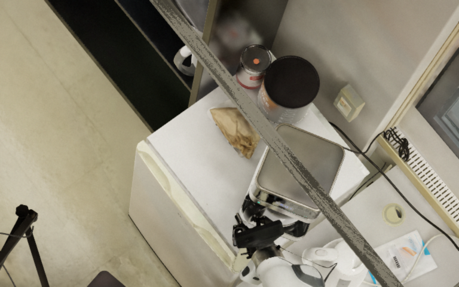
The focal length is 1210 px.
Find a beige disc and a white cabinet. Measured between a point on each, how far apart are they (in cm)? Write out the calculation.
Beige disc: at (392, 218), depth ~ 368.9 cm
White cabinet: at (178, 234), depth ~ 374.2 cm
Gap across the image ~ 65.9 cm
Depth gap = 374.2 - 368.9 = 5.3 cm
Total distance = sqrt(gap across the image**2 + depth gap**2) = sqrt(65.9**2 + 5.3**2) = 66.1 cm
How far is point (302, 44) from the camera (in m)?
3.58
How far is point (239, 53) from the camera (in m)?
3.54
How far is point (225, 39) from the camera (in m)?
3.30
